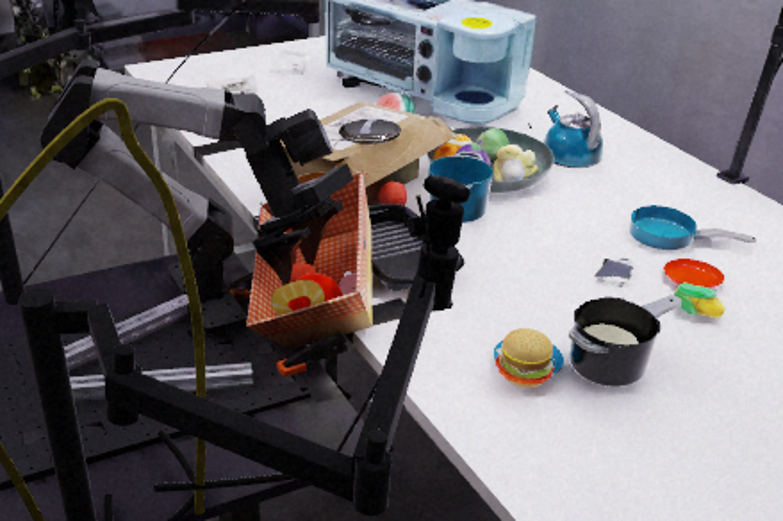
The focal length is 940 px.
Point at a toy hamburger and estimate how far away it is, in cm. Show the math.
Pixel: (516, 350)
Opposite edges: (525, 328), (525, 386)
Apparent span = 386 - 328 = 58 px
True span ≈ 7.9 cm
Depth = focal length · true span / apparent span = 940 · 7.9 / 58 = 128.0 cm
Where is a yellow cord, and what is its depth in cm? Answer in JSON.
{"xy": [179, 231], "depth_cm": 90.8}
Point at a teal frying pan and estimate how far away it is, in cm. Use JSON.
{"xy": [653, 231], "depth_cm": 165.5}
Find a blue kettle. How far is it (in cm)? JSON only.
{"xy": [591, 154], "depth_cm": 185.4}
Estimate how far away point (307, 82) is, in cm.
221.9
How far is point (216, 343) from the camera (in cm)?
142.7
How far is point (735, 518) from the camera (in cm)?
110.5
